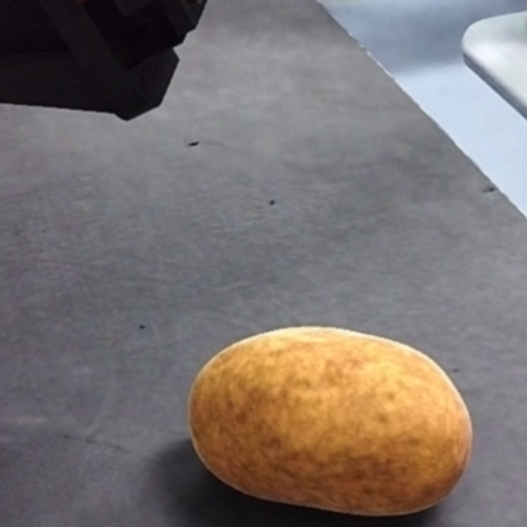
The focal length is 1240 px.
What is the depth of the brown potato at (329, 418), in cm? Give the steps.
True span: about 9.3 cm
Edges: (189, 395), (471, 442)
Apparent span = sqrt((471 - 189)^2 + (442 - 395)^2) = 286 px
Depth = focal length * true span / apparent span = 1240 * 9.3 / 286 = 40.3 cm
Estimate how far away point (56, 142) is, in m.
0.64
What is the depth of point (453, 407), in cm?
38.4
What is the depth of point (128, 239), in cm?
55.9
